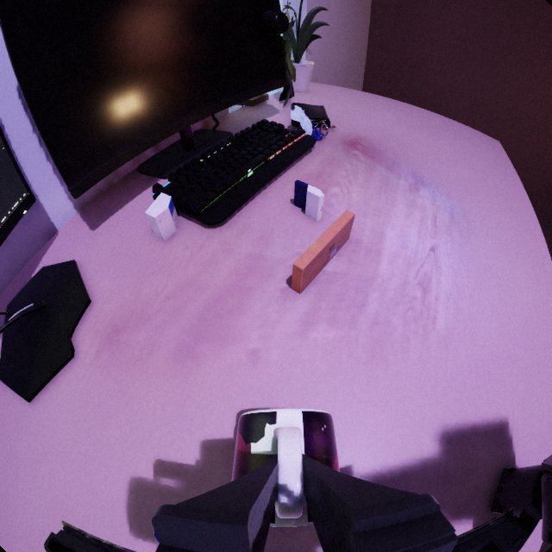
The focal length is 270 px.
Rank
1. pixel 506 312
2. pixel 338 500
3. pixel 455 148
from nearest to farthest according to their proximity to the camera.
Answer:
pixel 338 500 → pixel 506 312 → pixel 455 148

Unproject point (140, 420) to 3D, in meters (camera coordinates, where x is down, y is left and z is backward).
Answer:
(0.150, 0.141, -0.223)

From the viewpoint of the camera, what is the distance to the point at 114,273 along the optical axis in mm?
341

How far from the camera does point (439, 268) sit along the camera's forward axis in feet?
1.11

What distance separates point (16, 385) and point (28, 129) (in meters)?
0.41

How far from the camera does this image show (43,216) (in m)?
0.37

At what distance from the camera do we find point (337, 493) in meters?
0.07

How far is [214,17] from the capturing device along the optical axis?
0.34 meters

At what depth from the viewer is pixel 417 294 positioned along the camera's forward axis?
313mm

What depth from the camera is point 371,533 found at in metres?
0.05

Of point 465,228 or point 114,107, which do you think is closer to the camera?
point 114,107

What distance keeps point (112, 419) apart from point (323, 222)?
0.38 metres

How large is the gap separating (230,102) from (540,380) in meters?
0.75

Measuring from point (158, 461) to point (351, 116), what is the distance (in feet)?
3.06

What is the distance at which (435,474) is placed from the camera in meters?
0.18

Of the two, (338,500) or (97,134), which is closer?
(338,500)

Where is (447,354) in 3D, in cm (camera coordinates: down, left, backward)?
(9.4, -20.3, -26.1)
